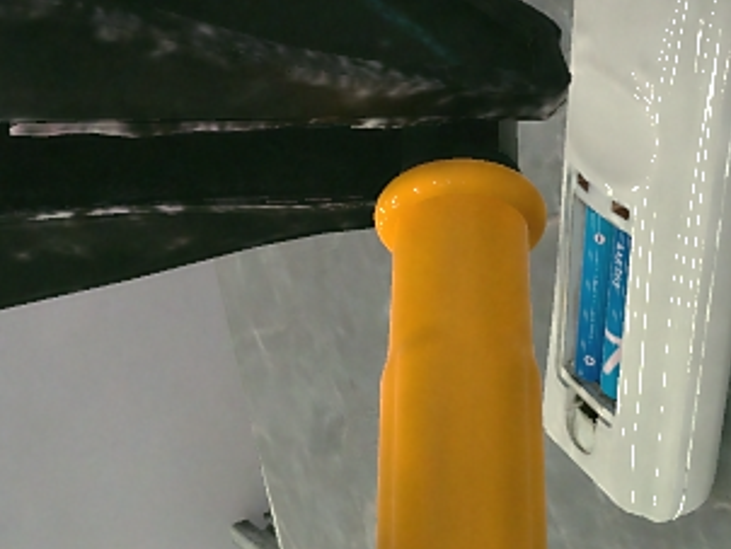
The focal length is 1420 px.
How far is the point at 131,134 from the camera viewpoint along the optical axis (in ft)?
0.484

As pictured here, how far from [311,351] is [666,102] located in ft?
1.008

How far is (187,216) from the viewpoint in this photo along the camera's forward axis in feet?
0.539

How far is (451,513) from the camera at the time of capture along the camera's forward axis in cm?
13.3

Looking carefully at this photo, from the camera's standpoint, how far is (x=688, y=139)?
0.264 meters

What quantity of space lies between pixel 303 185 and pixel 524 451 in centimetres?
4.6

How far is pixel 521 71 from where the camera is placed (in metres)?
0.158

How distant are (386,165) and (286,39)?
0.024m

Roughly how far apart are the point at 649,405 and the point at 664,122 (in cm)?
6.5

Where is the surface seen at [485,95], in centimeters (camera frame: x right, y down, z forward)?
(1.3, -2.0, 15.5)

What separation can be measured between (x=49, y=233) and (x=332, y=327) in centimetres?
36.2

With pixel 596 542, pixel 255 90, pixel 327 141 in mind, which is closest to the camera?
pixel 255 90

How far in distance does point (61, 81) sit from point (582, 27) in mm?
160

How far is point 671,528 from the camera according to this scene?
338 mm

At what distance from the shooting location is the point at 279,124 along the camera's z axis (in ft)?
0.500

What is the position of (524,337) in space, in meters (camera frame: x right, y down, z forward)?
(0.017, 0.007, 0.148)

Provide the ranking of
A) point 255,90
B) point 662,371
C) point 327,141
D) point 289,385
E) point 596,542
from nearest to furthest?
1. point 255,90
2. point 327,141
3. point 662,371
4. point 596,542
5. point 289,385

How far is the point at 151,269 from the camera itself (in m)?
0.172

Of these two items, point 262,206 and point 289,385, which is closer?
point 262,206

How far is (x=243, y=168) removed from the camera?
0.168 meters

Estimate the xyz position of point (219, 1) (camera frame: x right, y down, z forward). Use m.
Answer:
(-0.016, -0.030, 0.155)

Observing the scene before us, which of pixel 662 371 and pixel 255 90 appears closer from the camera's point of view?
pixel 255 90

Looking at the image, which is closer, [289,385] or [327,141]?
[327,141]
